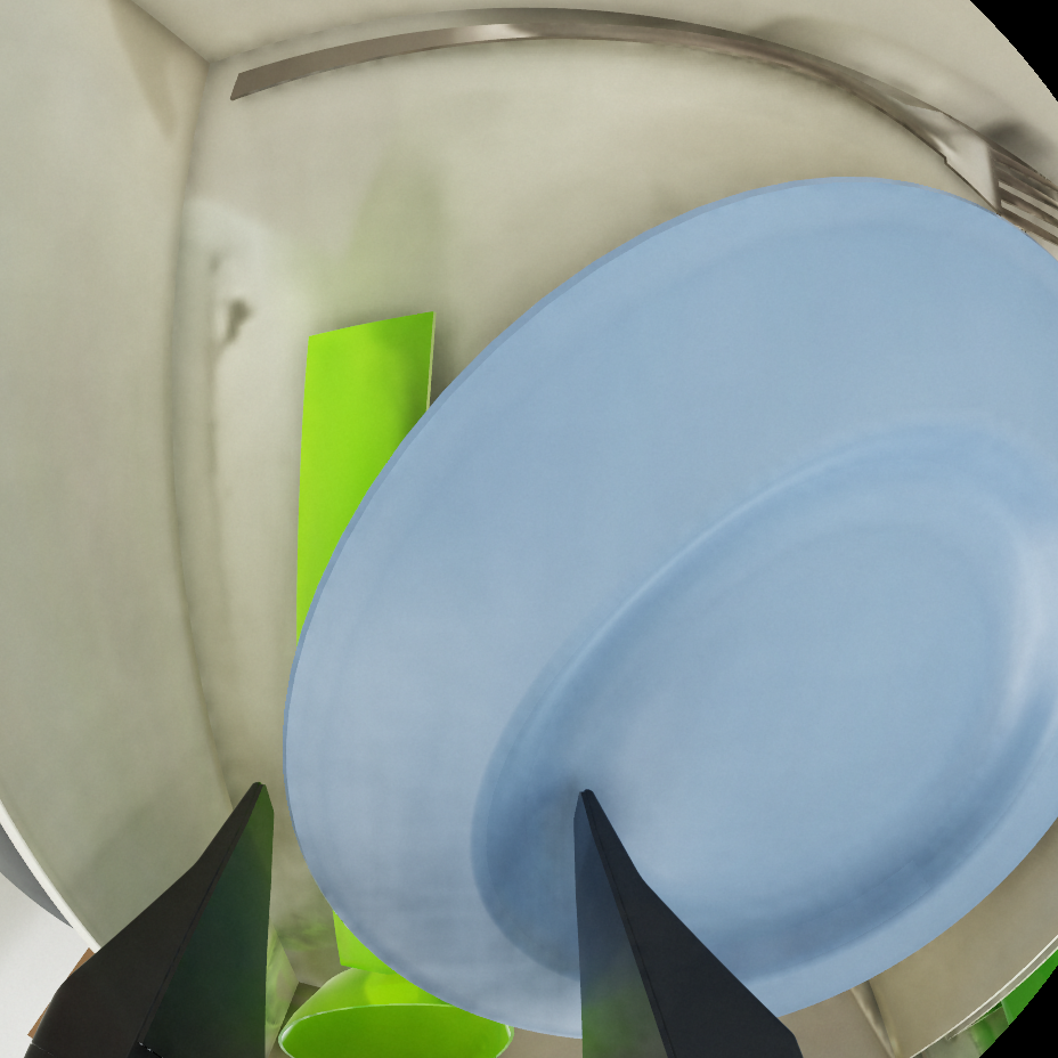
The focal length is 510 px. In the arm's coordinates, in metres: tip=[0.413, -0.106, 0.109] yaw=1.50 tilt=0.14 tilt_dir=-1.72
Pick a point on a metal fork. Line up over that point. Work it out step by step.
Metal fork: at (314, 59)
Going straight down, the gripper lands at: (435, 754)
Gap right in the image ≈ -0.026 m
Gap up in the image ≈ 0.176 m
Image right, in the arm's axes = (cos(yaw), sin(yaw)) = (cos(1.50), sin(1.50)) = (0.071, 0.997)
Image up, in the arm's axes = (-sin(yaw), cos(yaw)) = (-0.997, 0.071)
Move = gap right · image right + gap up · image up = -0.026 · (0.071, 0.997) + 0.176 · (-0.997, 0.071) = (-0.177, -0.013) m
New position = tip + move = (0.413, -0.106) + (-0.177, -0.013) = (0.236, -0.119) m
Distance to move = √((-0.177)² + (-0.013)²) = 0.177 m
Lined up already (within 0.02 m)? 0.177 ≥ 0.02, so no
